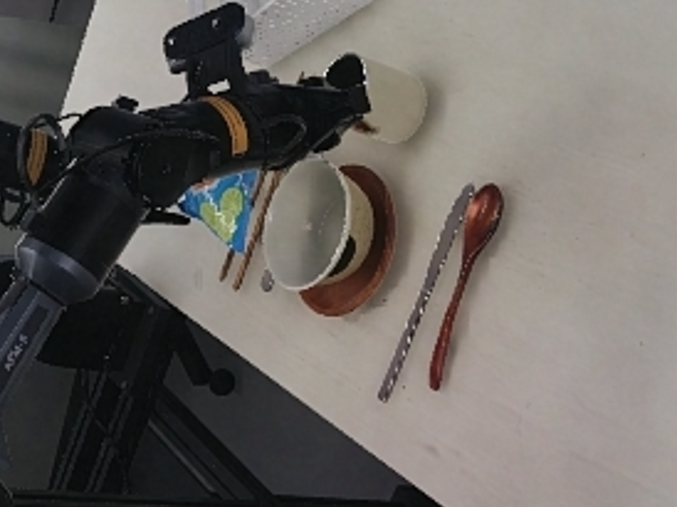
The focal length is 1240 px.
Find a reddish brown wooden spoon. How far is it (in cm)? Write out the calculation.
Position in the image: (490, 204)
Opposite edges: (430, 377), (494, 185)
Size in the image = √((494 − 430)² + (377 − 185)²) = 202 px
Physical size ≈ 17.5 cm
Distance = focal length × physical size / size in the image = 1240 × 17.5 / 202 = 107.4 cm
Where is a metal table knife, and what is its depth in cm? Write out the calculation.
Position in the image: (448, 231)
Opposite edges: (380, 400), (468, 183)
Size in the image = √((468 − 380)² + (400 − 183)²) = 234 px
Physical size ≈ 21.1 cm
Distance = focal length × physical size / size in the image = 1240 × 21.1 / 234 = 111.8 cm
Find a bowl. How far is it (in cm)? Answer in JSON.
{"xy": [307, 241], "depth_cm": 120.4}
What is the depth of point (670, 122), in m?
0.940
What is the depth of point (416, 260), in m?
1.125
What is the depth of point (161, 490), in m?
1.403
